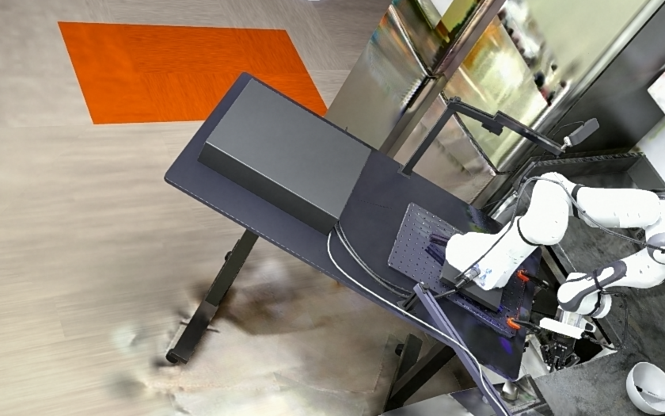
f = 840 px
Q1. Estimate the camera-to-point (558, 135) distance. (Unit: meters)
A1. roughly 2.97 meters

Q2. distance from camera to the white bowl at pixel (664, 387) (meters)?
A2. roughly 2.66 meters

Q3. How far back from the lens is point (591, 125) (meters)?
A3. roughly 2.60 meters

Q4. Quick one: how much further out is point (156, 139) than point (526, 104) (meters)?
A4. roughly 0.77 meters

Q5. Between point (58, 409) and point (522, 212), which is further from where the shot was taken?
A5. point (522, 212)

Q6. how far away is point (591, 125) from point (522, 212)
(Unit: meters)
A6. roughly 0.71 meters

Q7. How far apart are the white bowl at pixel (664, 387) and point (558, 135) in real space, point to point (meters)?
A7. roughly 0.92 meters

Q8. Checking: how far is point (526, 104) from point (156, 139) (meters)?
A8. roughly 1.63 meters

